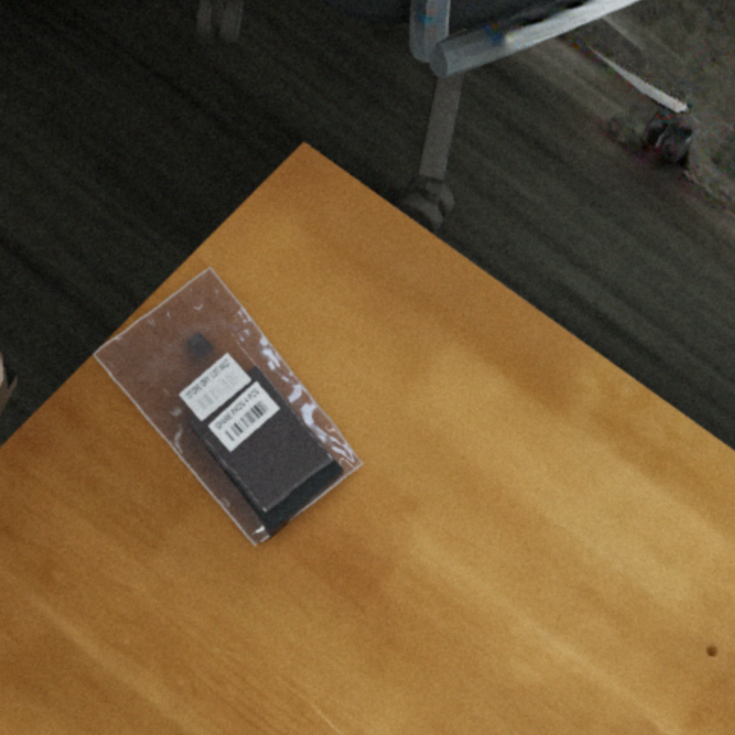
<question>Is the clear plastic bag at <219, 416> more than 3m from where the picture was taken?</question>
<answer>no</answer>
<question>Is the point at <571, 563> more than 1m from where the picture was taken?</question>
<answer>yes</answer>
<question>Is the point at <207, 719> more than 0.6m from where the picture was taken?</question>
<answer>yes</answer>
